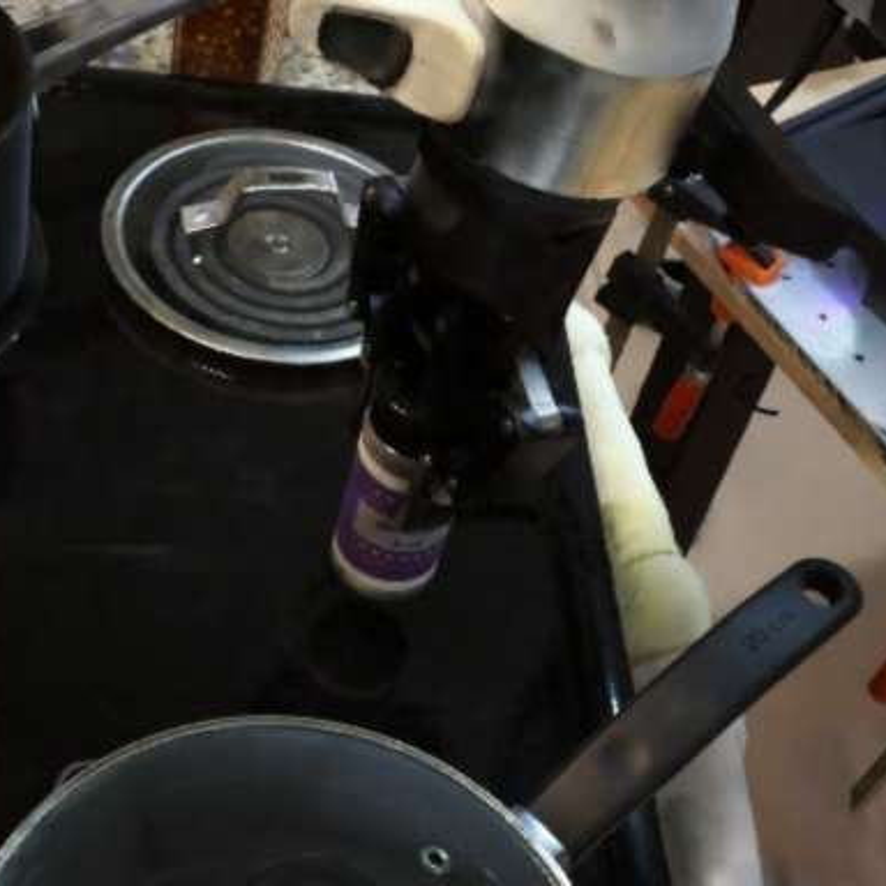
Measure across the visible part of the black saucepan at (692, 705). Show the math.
True size ≈ 3.0 cm
Edge pixels: (662, 671), (719, 735)
Size in pixels = √((719 − 662)² + (735 − 671)²) = 86 px
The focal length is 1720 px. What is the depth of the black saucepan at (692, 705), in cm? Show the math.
Distance from the camera = focal length × true size ÷ size in pixels = 1720 × 3.0 ÷ 86 = 60.0 cm
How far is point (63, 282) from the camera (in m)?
0.853
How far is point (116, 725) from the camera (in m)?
0.689
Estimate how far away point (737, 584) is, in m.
2.012
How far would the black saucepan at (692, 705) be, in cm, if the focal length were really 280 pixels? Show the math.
Distance from the camera = focal length × true size ÷ size in pixels = 280 × 3.0 ÷ 86 = 9.8 cm
